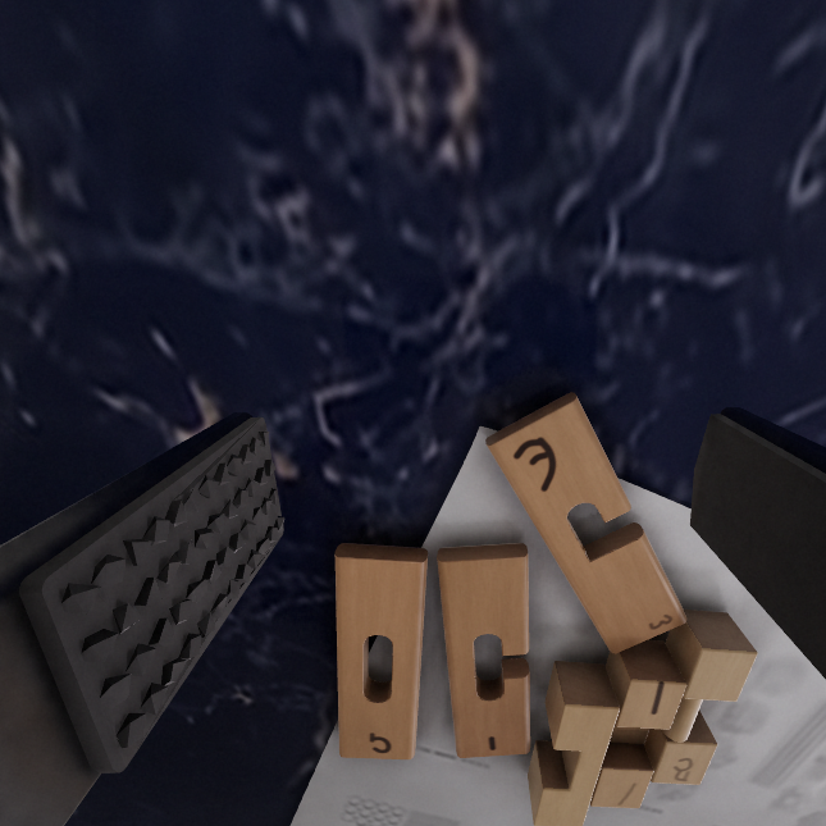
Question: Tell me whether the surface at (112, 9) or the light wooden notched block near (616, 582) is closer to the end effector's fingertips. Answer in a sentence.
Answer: In the comparison of the surface at (112, 9) and the light wooden notched block near (616, 582), the gripper's nearest is the light wooden notched block near (616, 582).

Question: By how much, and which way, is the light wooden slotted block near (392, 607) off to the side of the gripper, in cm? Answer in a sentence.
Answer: Laterally, the light wooden slotted block near (392, 607) lies away from the gripper tips by 2.9 centimeters left.

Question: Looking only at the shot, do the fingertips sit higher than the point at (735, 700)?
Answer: Yes.

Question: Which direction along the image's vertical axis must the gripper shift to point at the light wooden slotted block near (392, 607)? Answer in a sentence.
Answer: The gripper, to aim squarely at the light wooden slotted block near (392, 607), must move in the image down.

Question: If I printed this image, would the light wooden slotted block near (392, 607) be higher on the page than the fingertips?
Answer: No.

